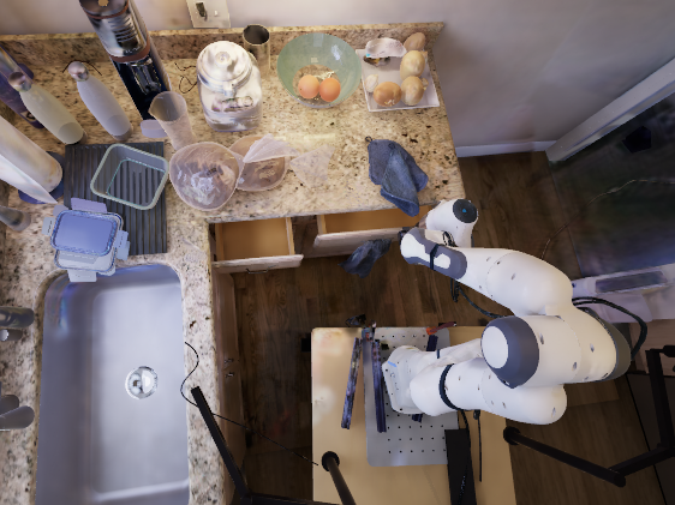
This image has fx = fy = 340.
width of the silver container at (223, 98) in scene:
20.3 centimetres
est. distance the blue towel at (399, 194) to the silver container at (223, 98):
65.3 centimetres
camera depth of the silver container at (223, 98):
107.9 centimetres
